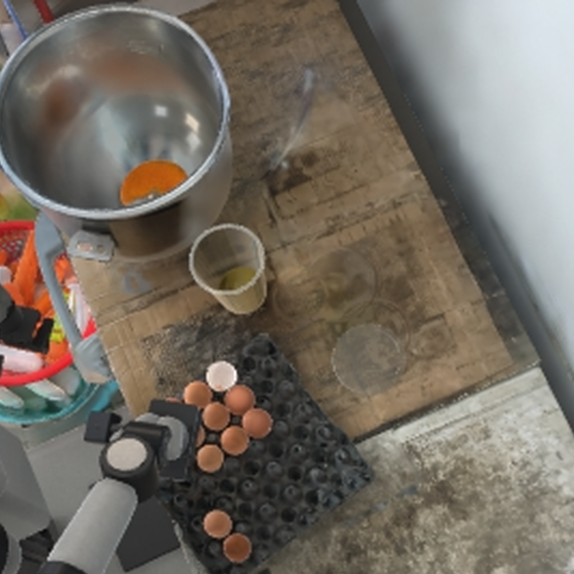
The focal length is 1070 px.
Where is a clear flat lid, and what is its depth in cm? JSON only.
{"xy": [368, 360], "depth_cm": 164.4}
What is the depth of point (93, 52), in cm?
156.2
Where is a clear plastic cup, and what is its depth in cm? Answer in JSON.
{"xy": [228, 274], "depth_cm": 167.7}
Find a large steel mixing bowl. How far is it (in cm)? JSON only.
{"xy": [140, 185], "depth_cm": 170.4}
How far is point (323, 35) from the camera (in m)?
1.78
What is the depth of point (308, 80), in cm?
176.0
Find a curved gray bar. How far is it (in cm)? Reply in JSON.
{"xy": [48, 233], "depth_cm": 172.2}
